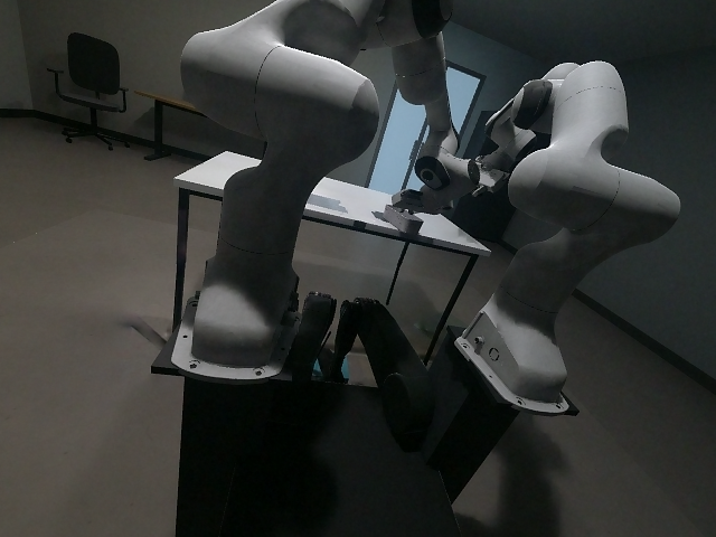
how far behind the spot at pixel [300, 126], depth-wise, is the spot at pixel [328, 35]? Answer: 5.0 centimetres
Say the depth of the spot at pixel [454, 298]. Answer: 133.0 centimetres
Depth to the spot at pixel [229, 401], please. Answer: 50.3 centimetres
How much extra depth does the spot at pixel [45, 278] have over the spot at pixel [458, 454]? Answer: 75.9 centimetres
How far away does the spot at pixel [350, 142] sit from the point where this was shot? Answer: 33.9 centimetres
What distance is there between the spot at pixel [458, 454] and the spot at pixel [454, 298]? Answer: 75.5 centimetres
